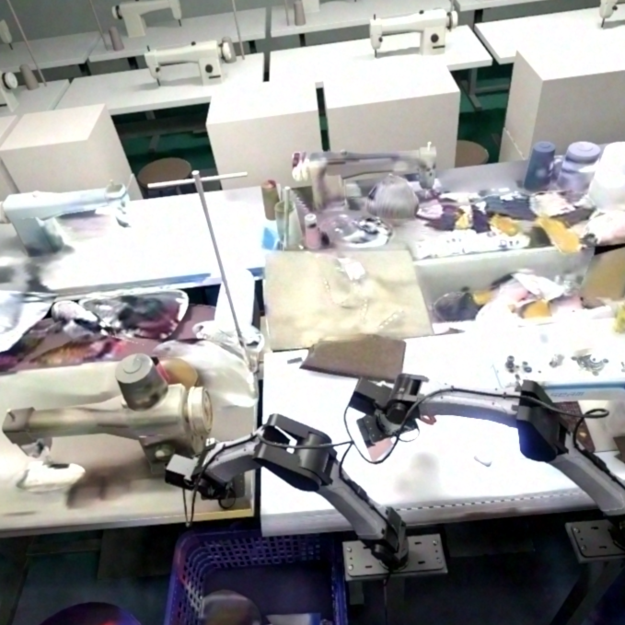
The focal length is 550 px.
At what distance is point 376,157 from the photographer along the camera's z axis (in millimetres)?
2015

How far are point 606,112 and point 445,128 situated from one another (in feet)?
2.04

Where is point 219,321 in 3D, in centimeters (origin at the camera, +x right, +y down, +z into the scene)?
(-28.9, 2.9, 171.1)

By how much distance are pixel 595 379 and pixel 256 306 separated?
1116 millimetres

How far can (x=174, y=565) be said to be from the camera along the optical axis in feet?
4.59

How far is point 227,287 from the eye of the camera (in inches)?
55.57

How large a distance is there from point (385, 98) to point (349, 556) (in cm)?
164.3

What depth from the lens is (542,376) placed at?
47.22 inches

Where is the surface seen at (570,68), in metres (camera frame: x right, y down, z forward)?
(0.981, -0.929, 2.121)

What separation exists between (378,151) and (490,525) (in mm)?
1462

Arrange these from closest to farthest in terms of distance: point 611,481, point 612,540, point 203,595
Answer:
point 611,481 → point 612,540 → point 203,595

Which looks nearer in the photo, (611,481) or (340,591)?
(611,481)

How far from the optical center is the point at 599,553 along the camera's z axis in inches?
44.27

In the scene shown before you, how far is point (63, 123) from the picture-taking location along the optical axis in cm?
227.9

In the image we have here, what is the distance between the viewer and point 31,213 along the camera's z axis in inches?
78.55

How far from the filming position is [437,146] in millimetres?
2244

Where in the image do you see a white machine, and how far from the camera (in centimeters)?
[30, 230], 204.3 centimeters

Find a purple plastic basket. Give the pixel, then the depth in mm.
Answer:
(264, 589), 1507 mm

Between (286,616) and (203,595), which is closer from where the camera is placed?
(286,616)

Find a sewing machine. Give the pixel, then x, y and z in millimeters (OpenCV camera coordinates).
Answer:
[32,428], at (-661, 274, 1293)
